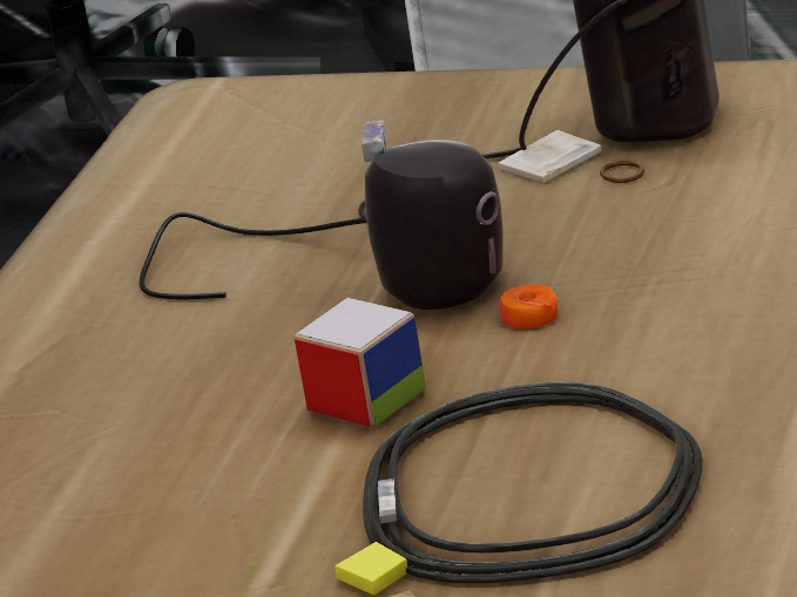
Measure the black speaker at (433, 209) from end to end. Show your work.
Actual size ~ 11.2 cm
Edges: (430, 140), (438, 308)
Size in the image = sqrt((438 - 430)**2 + (308 - 140)**2) = 168 px
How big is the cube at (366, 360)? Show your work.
Actual size ~ 7.6 cm
Edges: (300, 372), (420, 352)
Size in the image = sqrt((420 - 300)**2 + (372 - 352)**2) = 122 px
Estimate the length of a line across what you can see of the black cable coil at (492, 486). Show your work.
Actual size ~ 20.1 cm
Edges: (362, 505), (701, 457)
Size in the image = sqrt((701 - 362)**2 + (505 - 457)**2) = 342 px
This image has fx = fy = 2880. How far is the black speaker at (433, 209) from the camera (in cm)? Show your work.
Depth = focal length * actual size / size in the image = 2880 * 11.2 / 168 = 192.0 cm
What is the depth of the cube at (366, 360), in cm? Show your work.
Depth = focal length * actual size / size in the image = 2880 * 7.6 / 122 = 179.4 cm
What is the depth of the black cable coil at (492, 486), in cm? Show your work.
Depth = focal length * actual size / size in the image = 2880 * 20.1 / 342 = 169.3 cm
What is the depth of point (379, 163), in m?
1.889
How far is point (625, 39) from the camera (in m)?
2.053
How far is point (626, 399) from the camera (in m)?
1.755
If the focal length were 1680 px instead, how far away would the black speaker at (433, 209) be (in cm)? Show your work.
Depth = focal length * actual size / size in the image = 1680 * 11.2 / 168 = 112.0 cm
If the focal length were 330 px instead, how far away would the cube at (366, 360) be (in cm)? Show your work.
Depth = focal length * actual size / size in the image = 330 * 7.6 / 122 = 20.6 cm
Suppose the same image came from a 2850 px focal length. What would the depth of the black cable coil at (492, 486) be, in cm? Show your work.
Depth = focal length * actual size / size in the image = 2850 * 20.1 / 342 = 167.5 cm
